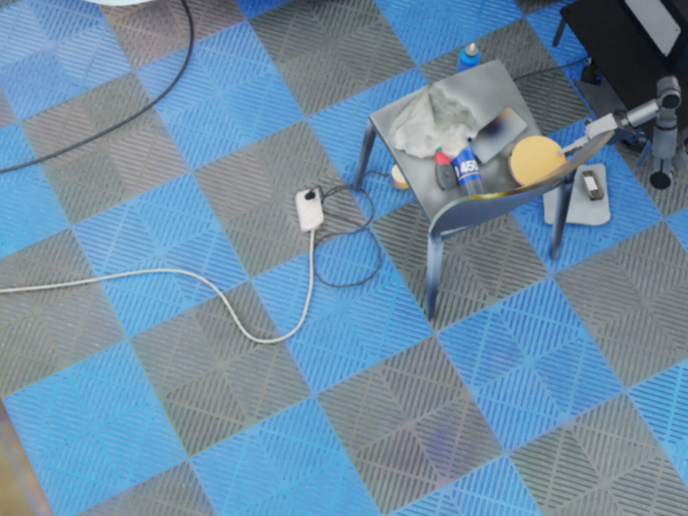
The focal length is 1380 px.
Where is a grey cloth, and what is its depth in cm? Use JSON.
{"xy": [411, 128], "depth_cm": 370.9}
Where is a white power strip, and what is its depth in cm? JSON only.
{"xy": [312, 205], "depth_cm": 412.3}
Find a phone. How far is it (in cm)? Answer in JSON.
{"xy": [496, 135], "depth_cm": 374.8}
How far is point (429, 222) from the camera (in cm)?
369.1
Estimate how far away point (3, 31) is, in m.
4.395
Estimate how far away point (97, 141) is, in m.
4.245
